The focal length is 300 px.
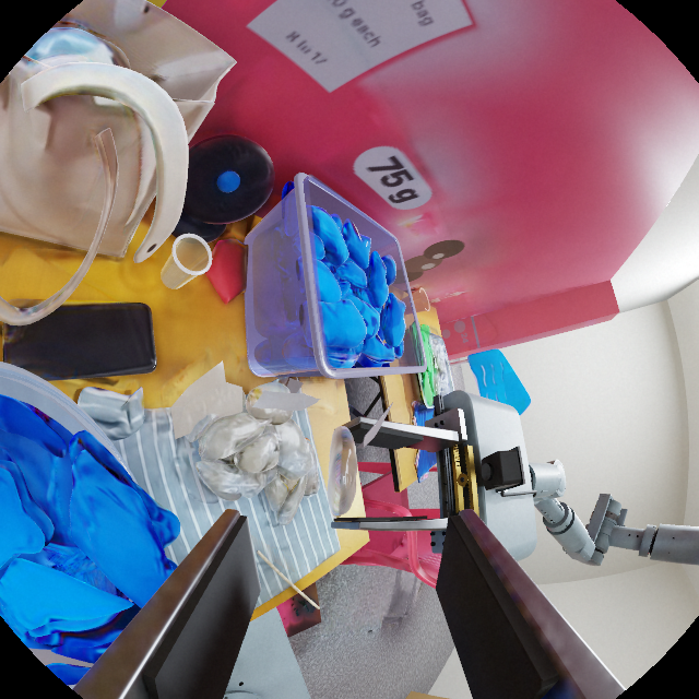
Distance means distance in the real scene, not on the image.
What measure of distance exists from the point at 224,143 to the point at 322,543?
553 millimetres

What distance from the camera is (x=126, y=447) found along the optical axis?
0.23 m

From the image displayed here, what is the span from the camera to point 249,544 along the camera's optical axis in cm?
6.4

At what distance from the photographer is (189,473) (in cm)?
27.7

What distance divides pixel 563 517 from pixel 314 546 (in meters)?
0.38

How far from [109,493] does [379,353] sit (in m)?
0.38

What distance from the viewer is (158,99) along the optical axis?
7.5 cm

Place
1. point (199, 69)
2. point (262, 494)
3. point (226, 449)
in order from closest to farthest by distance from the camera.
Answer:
1. point (199, 69)
2. point (226, 449)
3. point (262, 494)

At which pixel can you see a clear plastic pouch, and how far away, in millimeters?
[346,482], 104 millimeters

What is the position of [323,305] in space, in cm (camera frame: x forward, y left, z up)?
(33.2, 2.8, 4.9)

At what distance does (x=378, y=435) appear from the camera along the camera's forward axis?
0.588 ft

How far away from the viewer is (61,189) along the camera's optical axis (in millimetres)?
117

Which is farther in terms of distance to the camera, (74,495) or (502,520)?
(502,520)

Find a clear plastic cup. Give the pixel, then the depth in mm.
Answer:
(197, 263), 316 mm

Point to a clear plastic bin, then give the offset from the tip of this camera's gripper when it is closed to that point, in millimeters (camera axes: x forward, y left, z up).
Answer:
[280,352], offset (271, 79, 53)

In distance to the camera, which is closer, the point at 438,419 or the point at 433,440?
the point at 433,440

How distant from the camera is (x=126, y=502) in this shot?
13.5cm

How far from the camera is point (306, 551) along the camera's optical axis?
37.2cm

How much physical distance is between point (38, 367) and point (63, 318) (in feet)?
0.17

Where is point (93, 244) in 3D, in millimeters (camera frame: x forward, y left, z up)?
(132, 159, 66)
